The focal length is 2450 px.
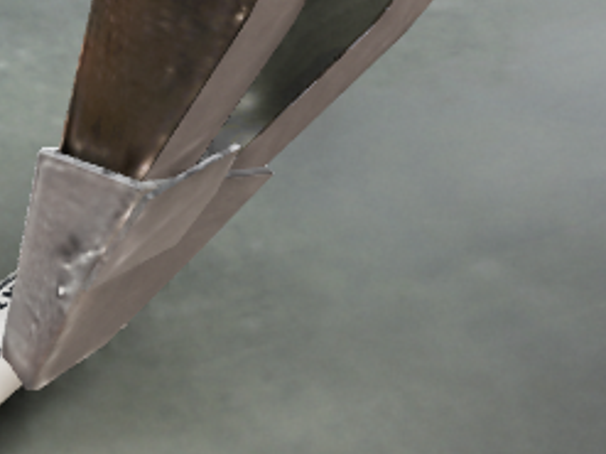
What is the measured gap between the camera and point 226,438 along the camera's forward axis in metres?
0.316

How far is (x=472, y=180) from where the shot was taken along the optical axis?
364mm

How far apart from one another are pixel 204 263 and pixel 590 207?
0.193 feet

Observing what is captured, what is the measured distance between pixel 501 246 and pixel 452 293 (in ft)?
0.044

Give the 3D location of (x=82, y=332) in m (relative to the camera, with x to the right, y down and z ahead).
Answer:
(-0.025, 0.012, 0.275)

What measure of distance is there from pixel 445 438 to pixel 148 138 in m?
0.082

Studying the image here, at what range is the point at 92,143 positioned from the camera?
10.21 inches

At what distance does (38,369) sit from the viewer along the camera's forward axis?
0.275 m

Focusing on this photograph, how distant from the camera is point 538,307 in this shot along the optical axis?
34.2cm

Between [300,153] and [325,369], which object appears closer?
[325,369]

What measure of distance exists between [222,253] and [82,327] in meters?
0.074

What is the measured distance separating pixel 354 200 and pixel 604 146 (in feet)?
0.138

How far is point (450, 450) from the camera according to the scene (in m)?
0.318

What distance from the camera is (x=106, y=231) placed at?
0.261 metres

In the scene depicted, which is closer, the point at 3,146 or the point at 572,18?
the point at 3,146

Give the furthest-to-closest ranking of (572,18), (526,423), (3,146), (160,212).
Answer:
(572,18) → (3,146) → (526,423) → (160,212)

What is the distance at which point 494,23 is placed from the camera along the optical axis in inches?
15.68

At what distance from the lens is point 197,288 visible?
340mm

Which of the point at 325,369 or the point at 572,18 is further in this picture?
the point at 572,18

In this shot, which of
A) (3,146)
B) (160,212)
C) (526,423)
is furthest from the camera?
(3,146)

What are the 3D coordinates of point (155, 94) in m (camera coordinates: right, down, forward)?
(-0.015, -0.014, 0.252)

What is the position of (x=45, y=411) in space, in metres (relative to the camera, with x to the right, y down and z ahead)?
(-0.034, 0.024, 0.318)
